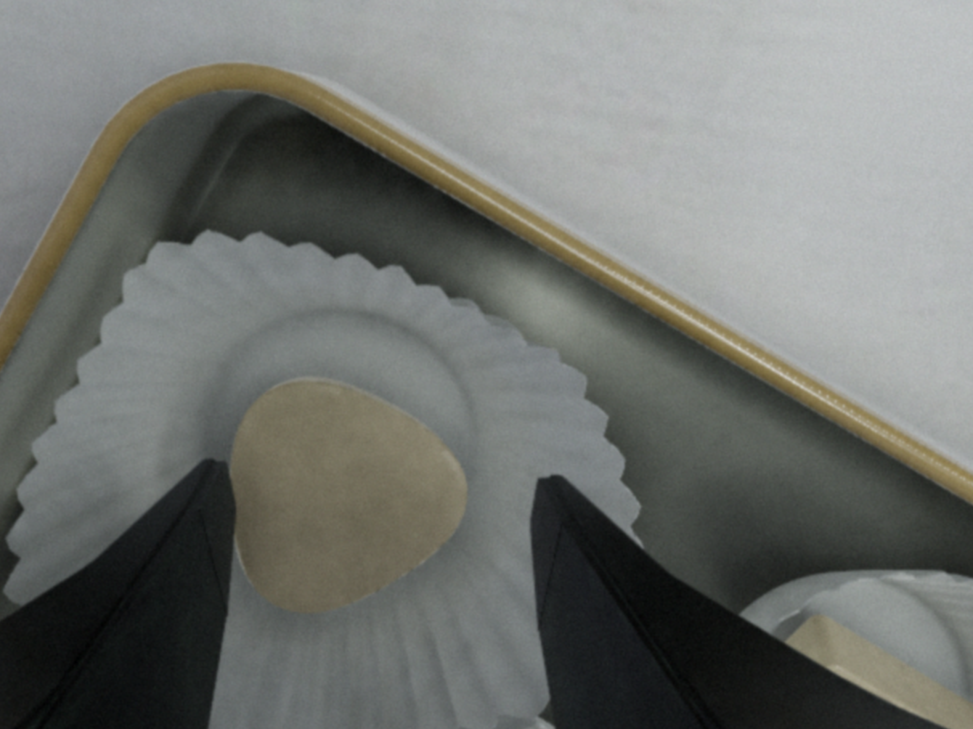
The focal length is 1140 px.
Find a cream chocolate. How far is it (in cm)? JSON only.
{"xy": [373, 500], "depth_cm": 15.7}
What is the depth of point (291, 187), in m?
0.173
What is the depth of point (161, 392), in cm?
16.4
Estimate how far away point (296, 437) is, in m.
0.155
